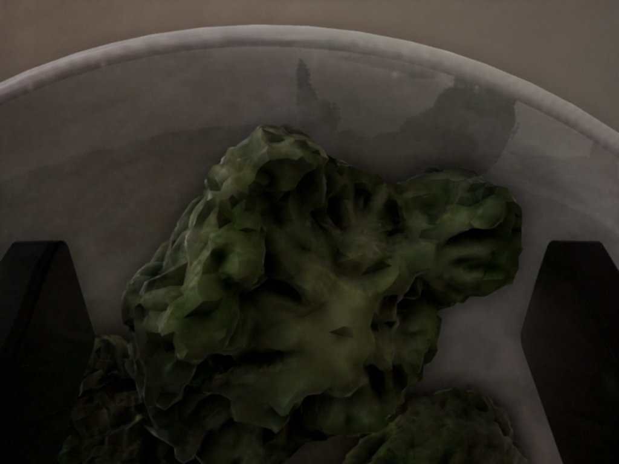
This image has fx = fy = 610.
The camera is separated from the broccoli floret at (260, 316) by 8.9 centimeters.
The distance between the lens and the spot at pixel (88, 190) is 11.7 centimeters.
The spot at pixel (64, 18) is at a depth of 14.4 centimeters.
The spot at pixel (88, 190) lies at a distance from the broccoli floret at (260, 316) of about 5.0 centimeters.
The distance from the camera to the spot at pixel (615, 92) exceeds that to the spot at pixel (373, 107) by 4.4 centimeters.
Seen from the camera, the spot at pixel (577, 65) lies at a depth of 14.6 centimeters.
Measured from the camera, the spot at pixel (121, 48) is 8.1 centimeters away.
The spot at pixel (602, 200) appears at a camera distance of 9.9 centimeters.
